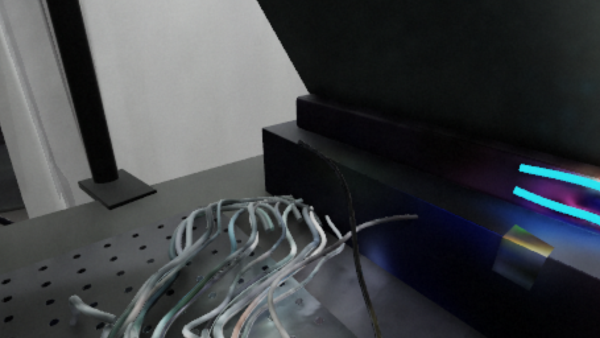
real distance the spot at pixel (533,98) to the spot at pixel (536,66) (millimetres)	27
depth of the spot at pixel (305,328) (millimetres)	263
farther item, the spot at pixel (376,87) vs the spot at pixel (533,98)	spot at pixel (376,87)
deeper of the spot at pixel (466,180) and the spot at pixel (553,194)	spot at pixel (466,180)
the spot at pixel (139,104) camera range (millimetres)	1667
the spot at pixel (536,66) observed depth (millimetres)	205
straight-line distance the spot at pixel (305,328) to the spot at pixel (376,87) (millimetres)	223
